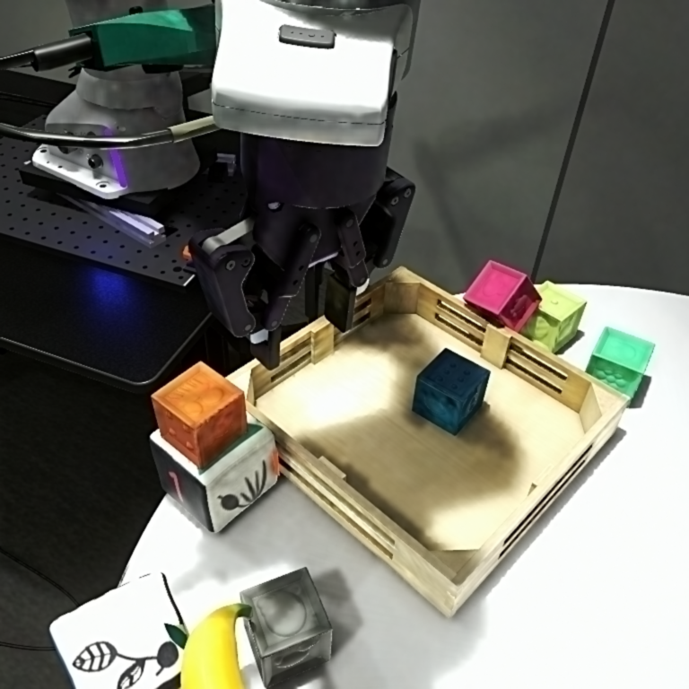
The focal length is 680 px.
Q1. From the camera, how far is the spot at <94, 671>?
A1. 45 centimeters

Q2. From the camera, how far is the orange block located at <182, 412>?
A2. 55 centimeters

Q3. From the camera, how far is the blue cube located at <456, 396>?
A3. 67 centimeters

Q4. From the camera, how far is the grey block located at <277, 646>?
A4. 49 centimeters

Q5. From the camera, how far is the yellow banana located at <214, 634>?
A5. 44 centimeters

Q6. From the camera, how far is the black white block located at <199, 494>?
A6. 57 centimeters

